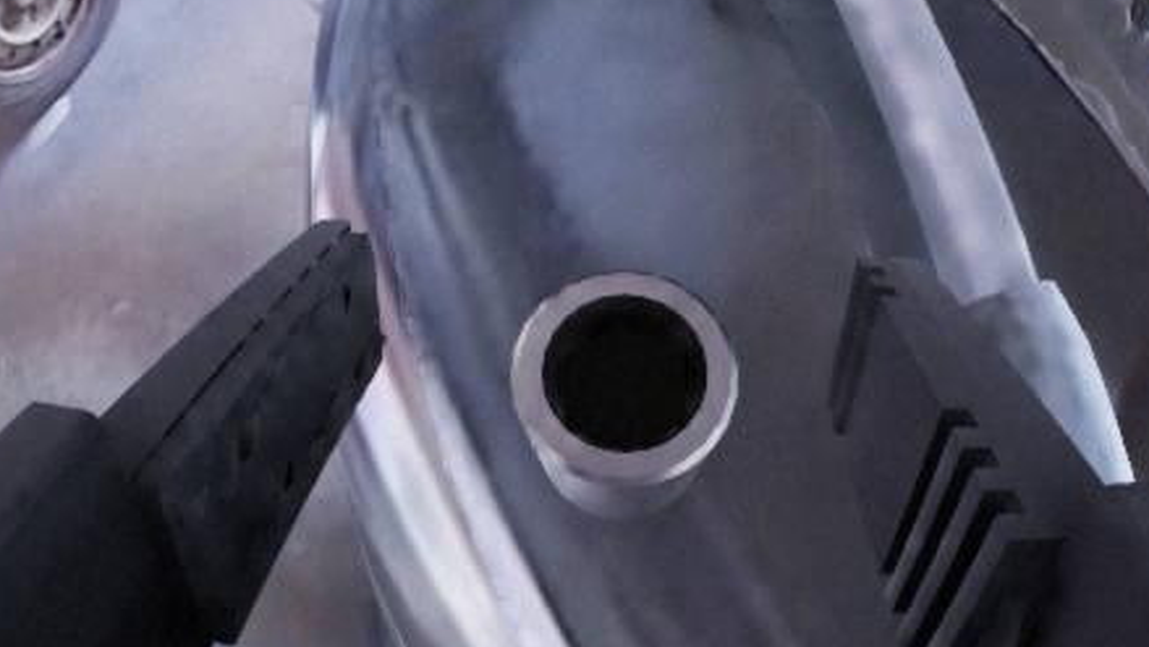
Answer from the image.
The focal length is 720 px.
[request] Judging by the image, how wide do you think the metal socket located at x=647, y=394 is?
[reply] About 2.6 cm.
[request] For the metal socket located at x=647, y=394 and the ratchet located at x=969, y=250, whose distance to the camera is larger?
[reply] The ratchet.
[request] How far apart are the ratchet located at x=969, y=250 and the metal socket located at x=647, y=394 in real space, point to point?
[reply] About 6.0 cm.
